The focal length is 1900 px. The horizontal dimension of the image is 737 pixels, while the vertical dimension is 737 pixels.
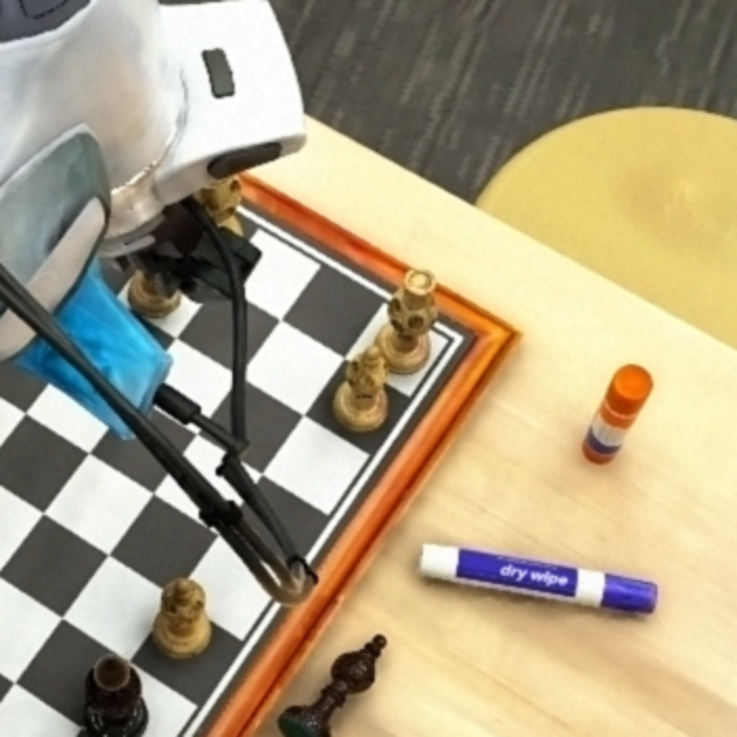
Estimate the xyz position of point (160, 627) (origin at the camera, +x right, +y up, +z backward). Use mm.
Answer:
(-100, -124, -904)

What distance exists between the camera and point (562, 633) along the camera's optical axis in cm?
95.5

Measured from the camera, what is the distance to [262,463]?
958 millimetres

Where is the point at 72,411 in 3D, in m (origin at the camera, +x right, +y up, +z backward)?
(-0.151, -0.022, -0.961)

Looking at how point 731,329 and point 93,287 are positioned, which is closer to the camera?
point 93,287

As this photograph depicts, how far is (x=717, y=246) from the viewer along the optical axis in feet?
4.703

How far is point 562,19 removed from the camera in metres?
2.359

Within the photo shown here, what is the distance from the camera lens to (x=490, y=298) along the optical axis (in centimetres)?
103.6

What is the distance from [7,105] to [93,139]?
0.159 feet

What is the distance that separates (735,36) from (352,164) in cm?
141.5

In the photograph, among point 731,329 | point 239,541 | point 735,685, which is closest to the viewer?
point 239,541

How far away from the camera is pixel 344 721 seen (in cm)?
92.4

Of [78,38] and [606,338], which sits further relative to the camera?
[606,338]

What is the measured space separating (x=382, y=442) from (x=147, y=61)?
13.71 inches

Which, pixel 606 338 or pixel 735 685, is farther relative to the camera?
pixel 606 338

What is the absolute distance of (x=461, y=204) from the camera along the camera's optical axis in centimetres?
106.1

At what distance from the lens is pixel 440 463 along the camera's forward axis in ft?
3.247

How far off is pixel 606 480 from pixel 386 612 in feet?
0.455

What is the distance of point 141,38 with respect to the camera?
0.652 m

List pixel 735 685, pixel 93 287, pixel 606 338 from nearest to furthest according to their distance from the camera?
pixel 93 287 < pixel 735 685 < pixel 606 338

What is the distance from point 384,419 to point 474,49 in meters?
1.422

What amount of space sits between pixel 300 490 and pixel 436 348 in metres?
0.109

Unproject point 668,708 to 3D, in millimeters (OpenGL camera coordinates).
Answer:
(148, -168, -943)
